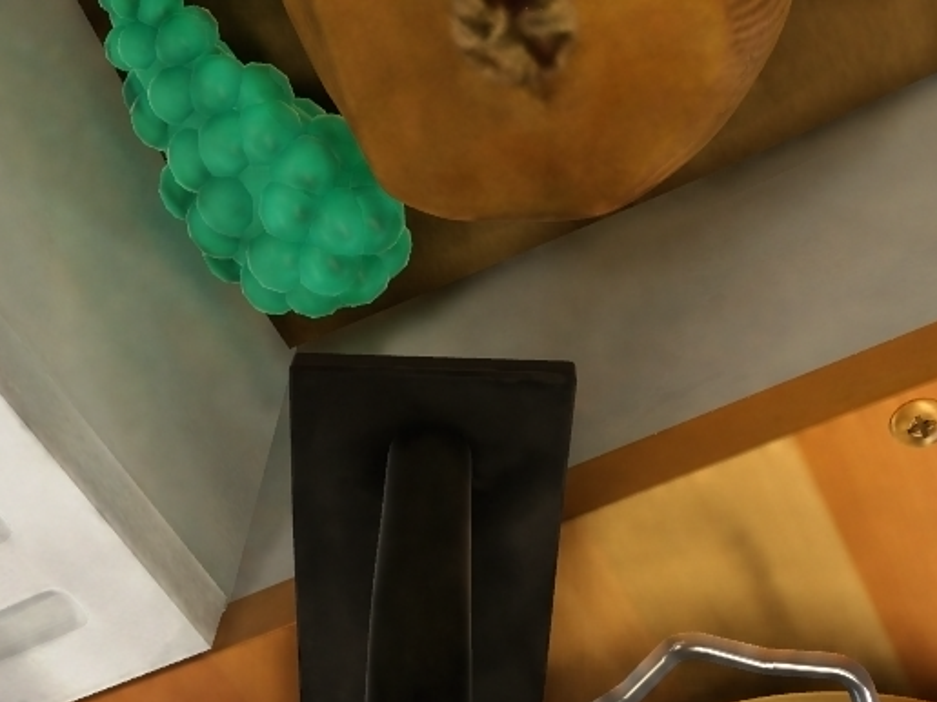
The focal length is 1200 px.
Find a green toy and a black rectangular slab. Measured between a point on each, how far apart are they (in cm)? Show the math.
Green toy: pixel (246, 188), depth: about 21.4 cm
Black rectangular slab: pixel (384, 551), depth: about 12.9 cm
Gap across the image: about 6.1 cm
Depth gap = 21.4 - 12.9 = 8.5 cm
Distance = sqrt(gap across the image^2 + depth gap^2) = sqrt(6.1^2 + 8.5^2) = 10.5 cm
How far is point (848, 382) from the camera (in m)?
0.150
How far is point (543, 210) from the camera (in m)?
0.175
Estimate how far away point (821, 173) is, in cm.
19.8
